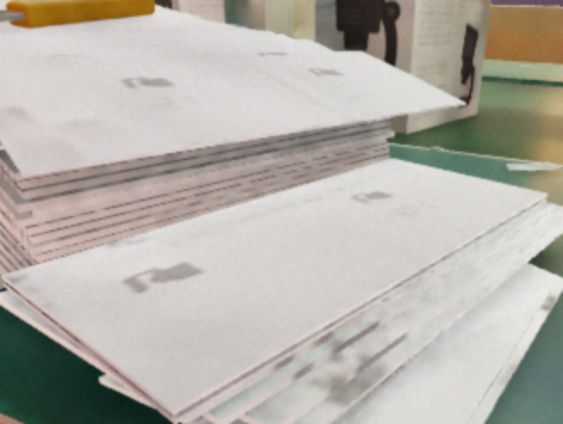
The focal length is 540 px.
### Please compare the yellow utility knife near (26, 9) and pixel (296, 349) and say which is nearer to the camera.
Pixel (296, 349).

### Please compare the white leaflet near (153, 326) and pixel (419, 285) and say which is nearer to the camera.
The white leaflet near (153, 326).

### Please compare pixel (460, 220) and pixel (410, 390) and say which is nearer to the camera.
Pixel (410, 390).

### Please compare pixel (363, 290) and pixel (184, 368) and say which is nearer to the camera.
Pixel (184, 368).

